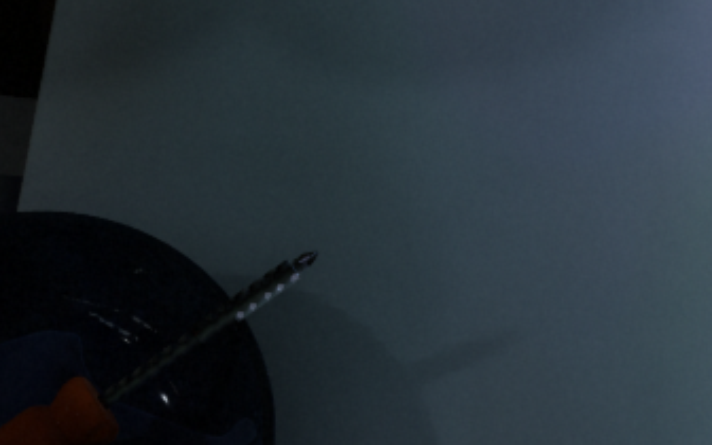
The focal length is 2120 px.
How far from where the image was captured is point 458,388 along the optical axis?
907 millimetres

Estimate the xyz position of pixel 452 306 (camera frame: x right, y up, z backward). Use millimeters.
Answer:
(41, -36, -925)

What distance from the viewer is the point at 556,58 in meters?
0.99

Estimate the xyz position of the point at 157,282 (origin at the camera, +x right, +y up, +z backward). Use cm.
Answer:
(-8.1, -2.5, -86.5)

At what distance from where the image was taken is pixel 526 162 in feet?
3.16

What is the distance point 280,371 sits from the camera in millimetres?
904

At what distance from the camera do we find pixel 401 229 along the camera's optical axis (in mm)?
942

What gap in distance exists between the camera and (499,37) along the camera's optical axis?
995 millimetres

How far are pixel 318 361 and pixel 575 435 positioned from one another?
0.365 feet

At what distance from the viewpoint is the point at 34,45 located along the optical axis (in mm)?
1643

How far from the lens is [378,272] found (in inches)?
36.64

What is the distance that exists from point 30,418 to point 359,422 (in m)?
0.15

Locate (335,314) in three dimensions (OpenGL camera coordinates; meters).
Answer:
(-0.009, -0.040, -0.919)

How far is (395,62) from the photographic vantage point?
98.4 cm
